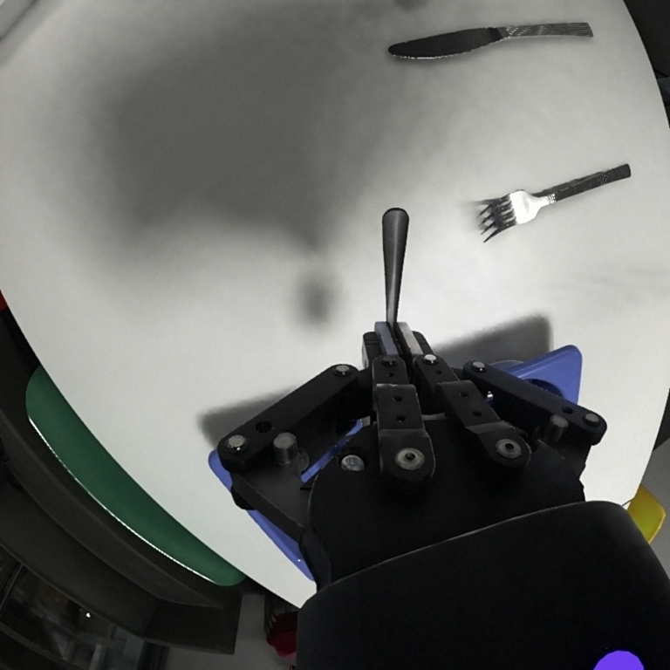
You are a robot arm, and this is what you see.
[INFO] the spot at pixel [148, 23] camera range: 150 millimeters.
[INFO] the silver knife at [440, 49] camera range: 168 millimeters.
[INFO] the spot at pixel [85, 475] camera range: 332 millimeters.
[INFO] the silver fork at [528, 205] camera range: 219 millimeters.
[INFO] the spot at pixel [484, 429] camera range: 78 millimeters.
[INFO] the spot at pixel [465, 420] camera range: 85 millimeters.
